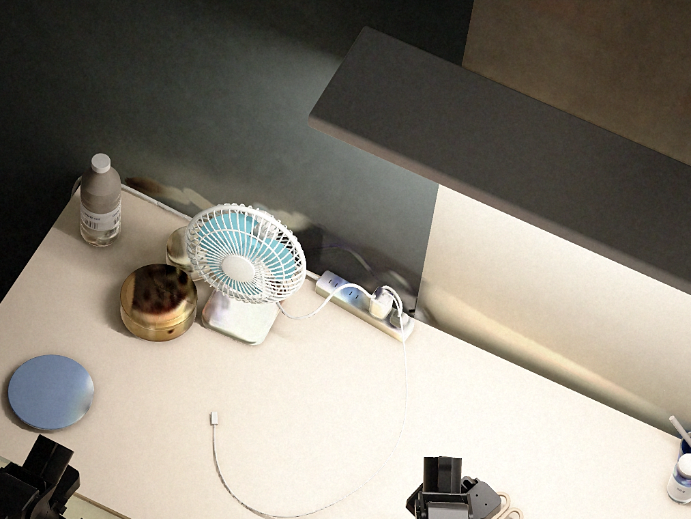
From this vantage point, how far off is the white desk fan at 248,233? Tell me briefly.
Roughly 416 cm.
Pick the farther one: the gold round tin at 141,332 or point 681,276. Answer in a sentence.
The gold round tin at 141,332 is further.
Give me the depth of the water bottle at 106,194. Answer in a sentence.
It's 431 cm away.
